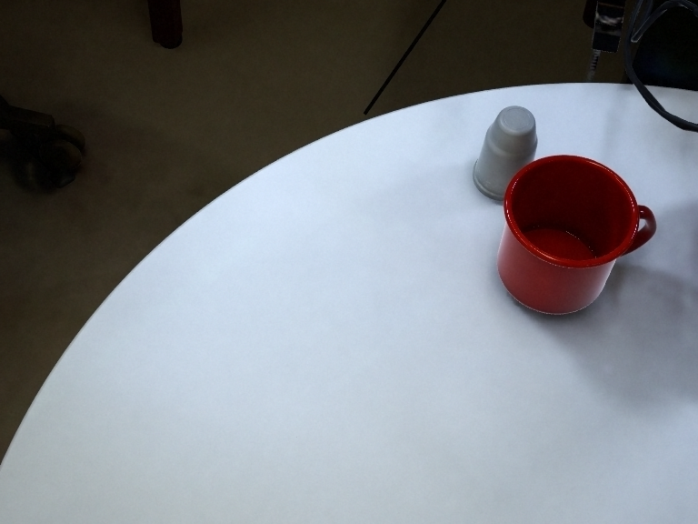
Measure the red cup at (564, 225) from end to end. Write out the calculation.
Physical span ≈ 11.2 cm
Edge pixels: (507, 289), (614, 171)
Span in pixels = √((614 - 507)² + (289 - 171)²) = 159 px
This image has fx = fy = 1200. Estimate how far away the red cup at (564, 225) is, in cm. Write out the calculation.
Depth = focal length × physical span / span in pixels = 1200 × 11.2 / 159 = 84.5 cm
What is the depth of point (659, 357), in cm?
85.2
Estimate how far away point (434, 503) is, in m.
0.787
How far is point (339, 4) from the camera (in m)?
2.013
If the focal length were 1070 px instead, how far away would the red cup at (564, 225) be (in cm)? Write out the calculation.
Depth = focal length × physical span / span in pixels = 1070 × 11.2 / 159 = 75.4 cm
